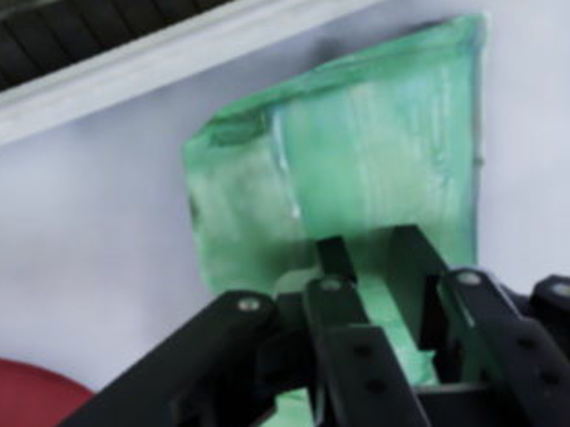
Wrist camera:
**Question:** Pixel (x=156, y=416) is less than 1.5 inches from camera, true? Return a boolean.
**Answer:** false

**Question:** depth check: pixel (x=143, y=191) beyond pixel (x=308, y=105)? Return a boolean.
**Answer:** true

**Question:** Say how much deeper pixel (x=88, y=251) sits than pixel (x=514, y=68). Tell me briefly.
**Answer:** Around 1.3 inches, I think.

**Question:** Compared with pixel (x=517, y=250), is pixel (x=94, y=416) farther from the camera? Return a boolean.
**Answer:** false

